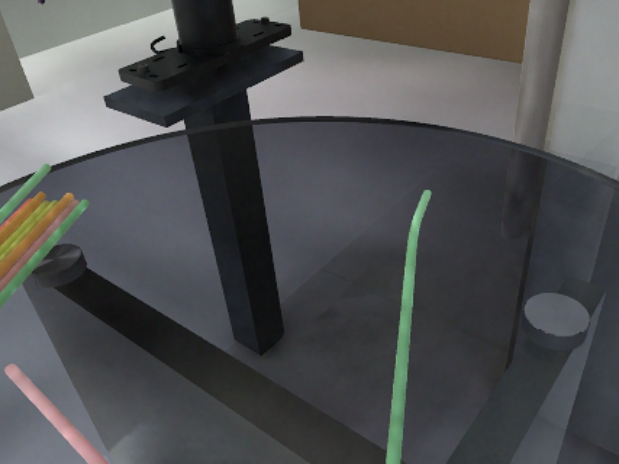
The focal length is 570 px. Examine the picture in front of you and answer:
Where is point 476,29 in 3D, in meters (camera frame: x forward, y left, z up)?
(1.767, -0.523, 0.635)

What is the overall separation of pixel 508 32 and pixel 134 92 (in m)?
1.428

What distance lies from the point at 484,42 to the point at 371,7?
43.1 centimetres

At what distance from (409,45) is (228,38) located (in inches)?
58.84

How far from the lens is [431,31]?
186.8 centimetres

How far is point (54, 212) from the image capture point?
1.349ft

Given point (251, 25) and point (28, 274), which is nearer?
point (28, 274)

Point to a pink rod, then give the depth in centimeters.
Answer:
(57, 422), 26.6 centimeters

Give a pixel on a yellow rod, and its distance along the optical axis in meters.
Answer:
(25, 225), 0.410 meters

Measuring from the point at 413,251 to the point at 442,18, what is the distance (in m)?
1.672

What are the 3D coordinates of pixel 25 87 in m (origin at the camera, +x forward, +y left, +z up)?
(1.819, 0.907, 0.461)

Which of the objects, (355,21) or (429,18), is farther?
(355,21)

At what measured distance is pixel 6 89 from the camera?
1.777 metres

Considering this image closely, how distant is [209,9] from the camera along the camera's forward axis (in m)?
0.565

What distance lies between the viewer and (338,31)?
2111mm

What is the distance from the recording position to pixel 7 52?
68.75 inches

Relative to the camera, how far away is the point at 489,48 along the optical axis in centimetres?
177.0

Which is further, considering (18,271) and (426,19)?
(426,19)

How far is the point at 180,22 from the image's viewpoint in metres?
0.578
